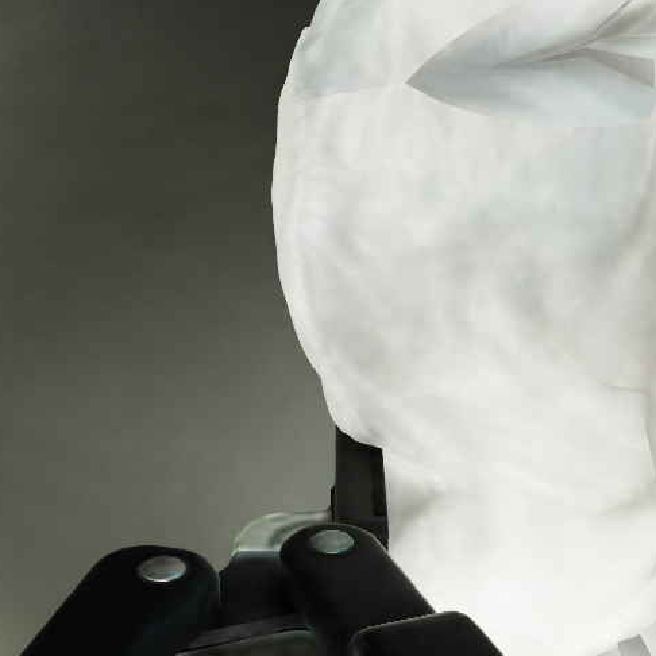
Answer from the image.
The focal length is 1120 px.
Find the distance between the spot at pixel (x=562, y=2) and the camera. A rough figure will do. 13 cm
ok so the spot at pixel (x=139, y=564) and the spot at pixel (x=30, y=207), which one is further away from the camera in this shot the spot at pixel (x=30, y=207)
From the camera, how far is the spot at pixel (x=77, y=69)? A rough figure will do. 28 cm
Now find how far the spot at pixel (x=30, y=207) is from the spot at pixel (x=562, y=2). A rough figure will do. 18 cm
